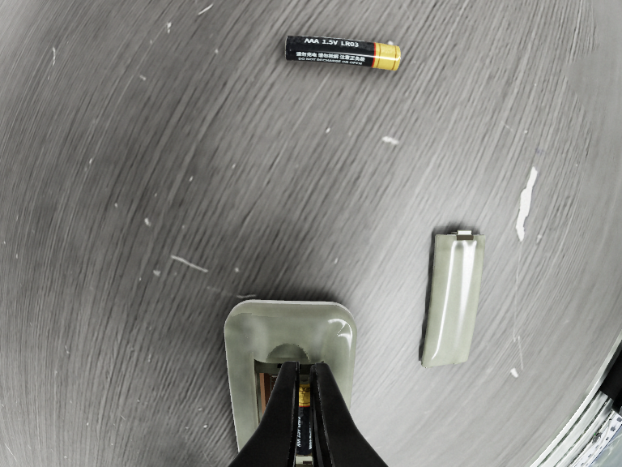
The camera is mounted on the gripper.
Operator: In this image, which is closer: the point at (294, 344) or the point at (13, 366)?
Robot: the point at (294, 344)
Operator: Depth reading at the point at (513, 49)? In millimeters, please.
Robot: 108 mm
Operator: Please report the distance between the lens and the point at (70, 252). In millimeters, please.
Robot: 115 mm
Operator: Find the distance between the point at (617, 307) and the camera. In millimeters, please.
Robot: 128 mm
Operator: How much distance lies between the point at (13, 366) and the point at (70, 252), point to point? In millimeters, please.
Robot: 118 mm
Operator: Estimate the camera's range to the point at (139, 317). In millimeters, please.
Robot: 120 mm
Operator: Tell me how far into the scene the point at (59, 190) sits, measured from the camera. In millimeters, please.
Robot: 112 mm
